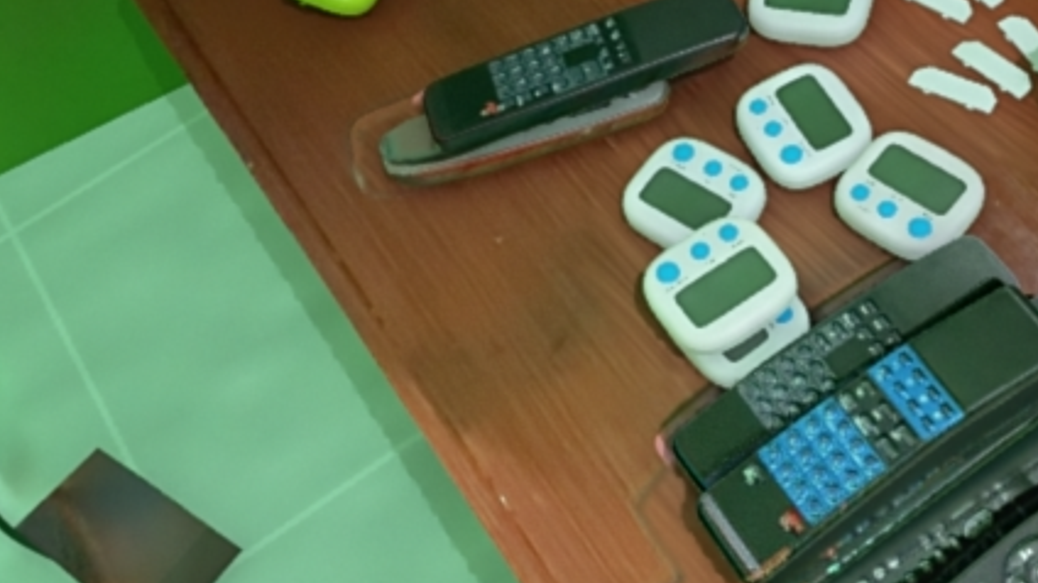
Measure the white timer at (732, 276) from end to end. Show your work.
Physical span ≈ 7.3 cm
Opposite edges: (663, 323), (777, 247)
Span in the image = √((777 − 663)² + (323 − 247)²) = 137 px
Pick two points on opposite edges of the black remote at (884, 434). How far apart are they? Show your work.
Physical span ≈ 4.9 cm
Opposite edges: (847, 384), (908, 467)
Span in the image = √((908 − 847)² + (467 − 384)²) = 103 px
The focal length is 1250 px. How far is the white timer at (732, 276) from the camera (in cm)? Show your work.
Depth = focal length × physical span ÷ span in the image = 1250 × 7.3 ÷ 137 = 66.6 cm
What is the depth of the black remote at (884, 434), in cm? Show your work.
Depth = focal length × physical span ÷ span in the image = 1250 × 4.9 ÷ 103 = 59.5 cm
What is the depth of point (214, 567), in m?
0.99
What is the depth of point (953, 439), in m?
0.60
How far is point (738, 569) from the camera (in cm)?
59.0
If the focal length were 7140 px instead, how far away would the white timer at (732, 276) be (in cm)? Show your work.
Depth = focal length × physical span ÷ span in the image = 7140 × 7.3 ÷ 137 = 380.5 cm
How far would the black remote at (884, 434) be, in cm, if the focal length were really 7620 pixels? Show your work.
Depth = focal length × physical span ÷ span in the image = 7620 × 4.9 ÷ 103 = 362.5 cm
